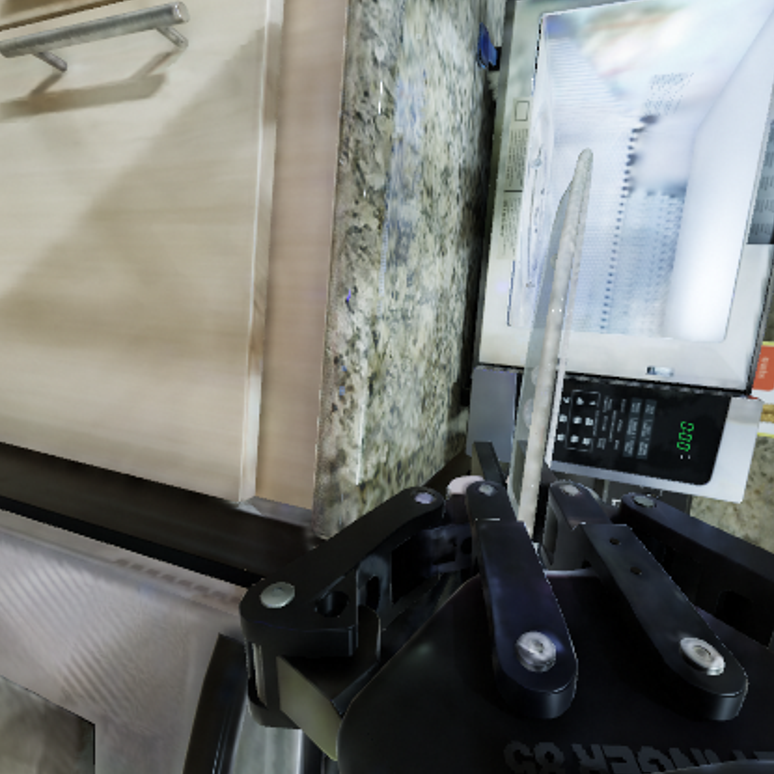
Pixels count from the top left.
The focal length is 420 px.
<question>To aim at the door at 116,241, where should the TCP go, across and up or down?</question>
<answer>0.301 metres to the left / 0.100 metres up</answer>
<question>Find the depth of the door at 116,241.</question>
<answer>roughly 0.362 metres</answer>
